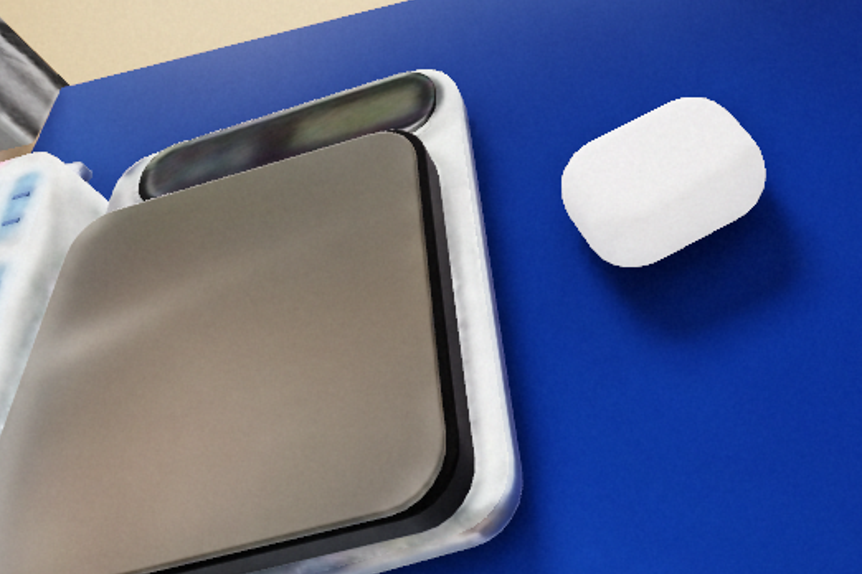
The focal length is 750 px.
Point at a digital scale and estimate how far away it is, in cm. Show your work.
Location: (347, 340)
Edges: (1, 430), (495, 294)
Apparent span = √((495 − 1)² + (430 − 294)²) = 512 px
Physical span ≈ 15.6 cm
Distance = focal length × physical span / apparent span = 750 × 15.6 / 512 = 22.9 cm
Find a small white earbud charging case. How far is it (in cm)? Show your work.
Location: (684, 144)
Edges: (576, 226), (749, 137)
Apparent span = √((749 − 576)² + (226 − 137)²) = 195 px
Physical span ≈ 5.9 cm
Distance = focal length × physical span / apparent span = 750 × 5.9 / 195 = 22.7 cm
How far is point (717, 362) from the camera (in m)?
0.214
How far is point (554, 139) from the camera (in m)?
0.281
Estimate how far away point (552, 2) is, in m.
0.327
